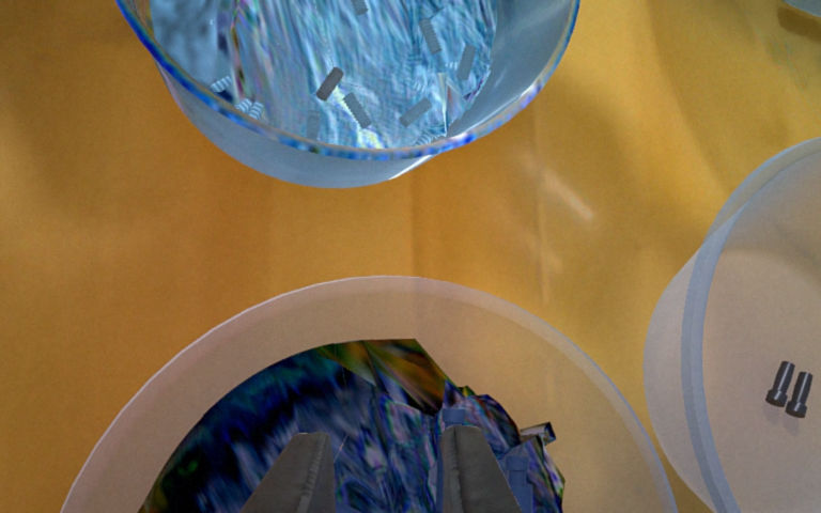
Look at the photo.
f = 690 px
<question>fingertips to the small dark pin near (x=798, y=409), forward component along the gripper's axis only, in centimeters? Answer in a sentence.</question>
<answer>The axial distance from the jaws to the small dark pin near (x=798, y=409) is 11.0 centimeters.</answer>
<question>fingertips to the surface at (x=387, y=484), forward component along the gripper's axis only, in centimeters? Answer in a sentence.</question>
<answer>The axial distance from the jaws to the surface at (x=387, y=484) is 5.6 centimeters.</answer>
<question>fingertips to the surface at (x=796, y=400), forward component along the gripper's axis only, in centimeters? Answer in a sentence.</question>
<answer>The axial distance from the jaws to the surface at (x=796, y=400) is 11.4 centimeters.</answer>
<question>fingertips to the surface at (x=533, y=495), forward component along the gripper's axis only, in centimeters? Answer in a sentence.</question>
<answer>The axial distance from the jaws to the surface at (x=533, y=495) is 5.8 centimeters.</answer>
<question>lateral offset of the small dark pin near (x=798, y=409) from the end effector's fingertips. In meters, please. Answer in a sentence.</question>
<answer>The side offset from the fingertips to the small dark pin near (x=798, y=409) works out to 0.142 meters to the right.</answer>
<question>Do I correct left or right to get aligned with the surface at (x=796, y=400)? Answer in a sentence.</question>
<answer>The surface at (x=796, y=400) is positioned to the gripper's right.</answer>
